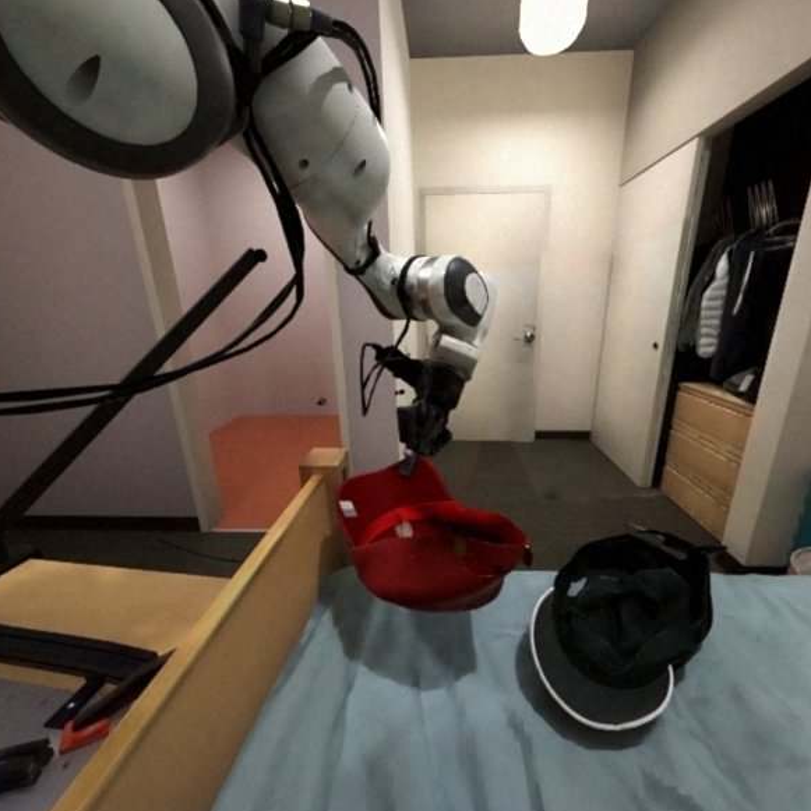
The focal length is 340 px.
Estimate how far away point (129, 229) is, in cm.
151.2
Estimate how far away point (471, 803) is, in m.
0.299
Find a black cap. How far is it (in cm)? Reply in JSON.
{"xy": [619, 672], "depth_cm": 39.9}
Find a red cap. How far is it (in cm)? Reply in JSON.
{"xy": [385, 518], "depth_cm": 49.0}
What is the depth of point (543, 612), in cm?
42.2
